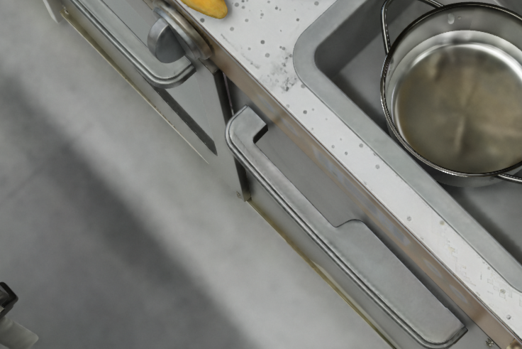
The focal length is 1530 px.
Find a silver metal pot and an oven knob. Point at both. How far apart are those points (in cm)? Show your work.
Silver metal pot: pixel (490, 114), depth ≈ 112.6 cm
Oven knob: pixel (162, 44), depth ≈ 112.9 cm
Offset in the image plane ≈ 24.7 cm
Depth offset = 112.9 − 112.6 = 0.3 cm
Total distance = √(offset in the image plane² + depth offset²) = √(24.7² + 0.3²) = 24.7 cm
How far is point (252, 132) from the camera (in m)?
1.197
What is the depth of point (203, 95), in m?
1.293
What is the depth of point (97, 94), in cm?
167.0
